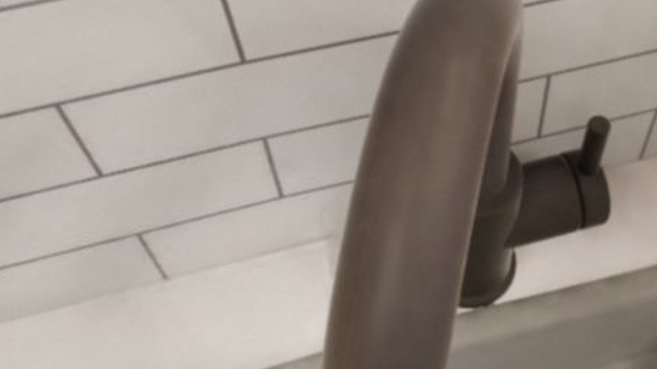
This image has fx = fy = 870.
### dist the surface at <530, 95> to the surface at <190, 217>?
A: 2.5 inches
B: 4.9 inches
B

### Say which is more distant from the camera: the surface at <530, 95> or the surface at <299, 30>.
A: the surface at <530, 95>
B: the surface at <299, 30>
A

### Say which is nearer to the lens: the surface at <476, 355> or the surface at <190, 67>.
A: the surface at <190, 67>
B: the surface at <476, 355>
A

